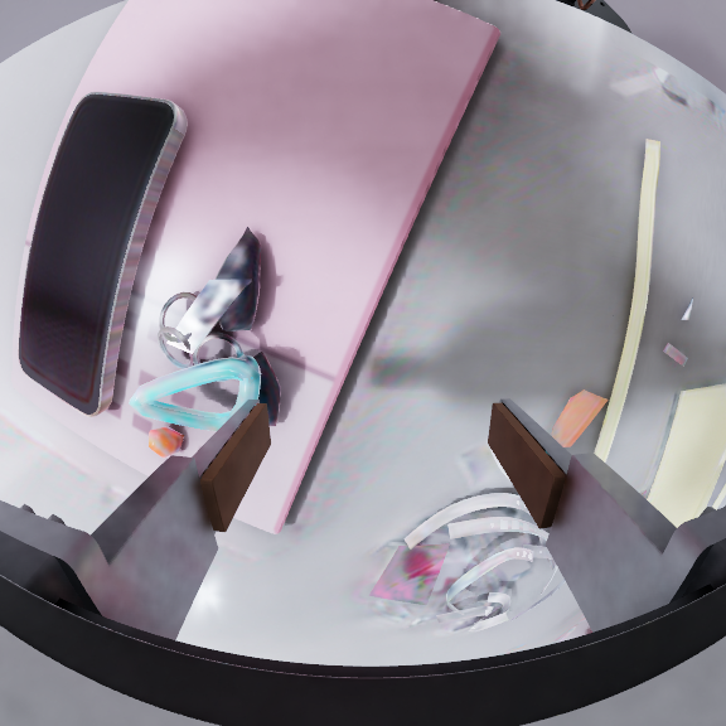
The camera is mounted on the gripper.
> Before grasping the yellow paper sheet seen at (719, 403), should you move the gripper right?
Yes.
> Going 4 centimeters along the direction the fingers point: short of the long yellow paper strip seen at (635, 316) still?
Yes.
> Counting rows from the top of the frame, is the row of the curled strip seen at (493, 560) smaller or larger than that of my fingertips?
The row number is larger for the curled strip seen at (493, 560).
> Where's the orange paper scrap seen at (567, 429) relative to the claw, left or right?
Right.
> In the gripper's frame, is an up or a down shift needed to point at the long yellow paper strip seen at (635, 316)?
Up.
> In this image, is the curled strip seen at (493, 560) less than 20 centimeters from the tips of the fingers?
Yes.
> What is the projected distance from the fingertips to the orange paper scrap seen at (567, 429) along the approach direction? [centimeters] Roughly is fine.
5 centimeters.
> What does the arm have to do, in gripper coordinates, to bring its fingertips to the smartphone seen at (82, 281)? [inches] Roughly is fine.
Left by 6 inches / up by 2 inches / forward by 1 inch.
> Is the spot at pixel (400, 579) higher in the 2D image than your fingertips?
No.
